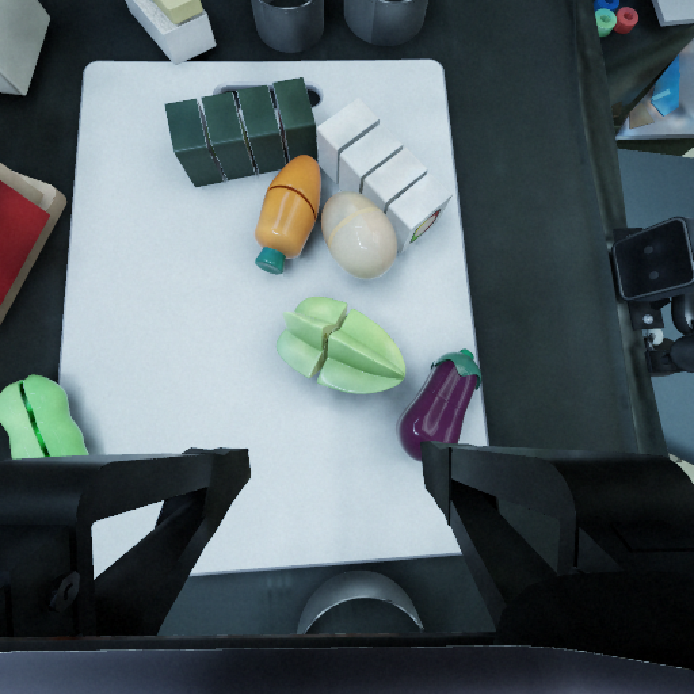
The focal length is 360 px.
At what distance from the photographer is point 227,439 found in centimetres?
22.8

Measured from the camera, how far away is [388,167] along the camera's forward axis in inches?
8.87

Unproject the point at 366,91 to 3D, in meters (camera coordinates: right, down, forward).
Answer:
(0.015, -0.198, 0.277)

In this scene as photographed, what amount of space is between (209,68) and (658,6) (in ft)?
2.525

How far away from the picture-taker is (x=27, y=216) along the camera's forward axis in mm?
229

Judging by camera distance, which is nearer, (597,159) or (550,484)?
(550,484)

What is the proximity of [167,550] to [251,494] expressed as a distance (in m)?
0.137

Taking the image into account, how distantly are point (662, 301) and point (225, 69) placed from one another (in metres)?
0.367

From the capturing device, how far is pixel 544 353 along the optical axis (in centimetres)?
25.5

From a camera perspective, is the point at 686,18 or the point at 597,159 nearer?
the point at 597,159

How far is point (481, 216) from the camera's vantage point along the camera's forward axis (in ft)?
0.892

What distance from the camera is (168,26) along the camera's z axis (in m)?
0.254

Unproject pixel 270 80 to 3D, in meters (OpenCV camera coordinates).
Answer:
(-0.059, -0.205, 0.275)

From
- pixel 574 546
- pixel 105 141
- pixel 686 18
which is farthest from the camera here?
pixel 686 18

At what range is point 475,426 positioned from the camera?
9.30 inches

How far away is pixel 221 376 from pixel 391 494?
133 mm

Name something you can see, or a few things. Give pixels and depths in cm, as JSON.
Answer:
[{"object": "green sushi slice", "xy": [271, 160], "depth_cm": 24.9}, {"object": "purple eggplant", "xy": [433, 420], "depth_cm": 20.5}, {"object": "beige ovoid toy", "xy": [373, 232], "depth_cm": 21.0}]

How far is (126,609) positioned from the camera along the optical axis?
7.7 cm
